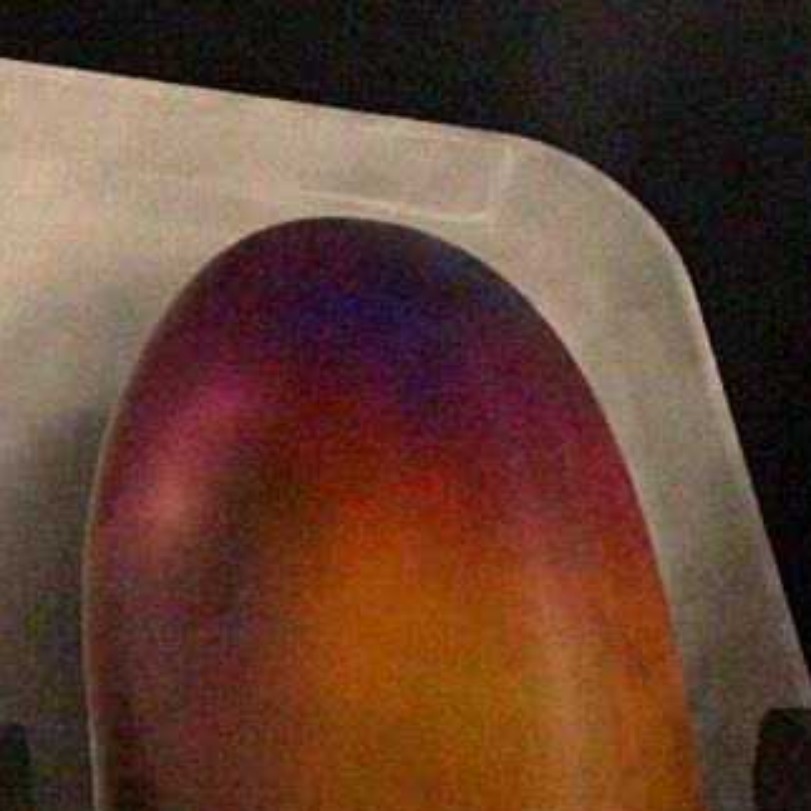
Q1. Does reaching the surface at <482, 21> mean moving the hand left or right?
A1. Right

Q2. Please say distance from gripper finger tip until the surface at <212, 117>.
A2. 120 millimetres

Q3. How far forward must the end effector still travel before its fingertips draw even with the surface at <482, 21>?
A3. 155 millimetres

